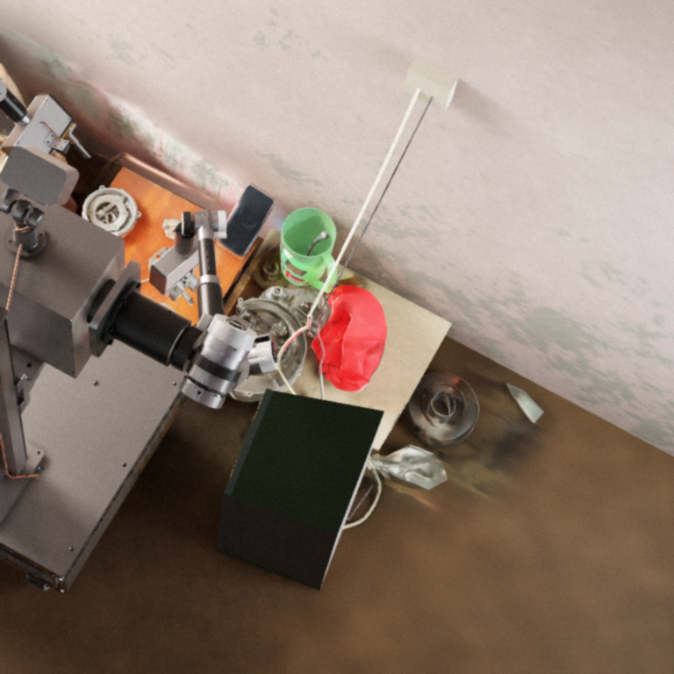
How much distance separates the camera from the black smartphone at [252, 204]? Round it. 4.5 metres
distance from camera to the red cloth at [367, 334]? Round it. 4.4 metres
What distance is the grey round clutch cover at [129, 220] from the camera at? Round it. 4.6 metres
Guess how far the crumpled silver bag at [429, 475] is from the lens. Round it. 4.5 metres
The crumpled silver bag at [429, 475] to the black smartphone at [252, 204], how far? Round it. 0.7 metres
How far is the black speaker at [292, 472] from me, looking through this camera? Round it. 4.1 metres
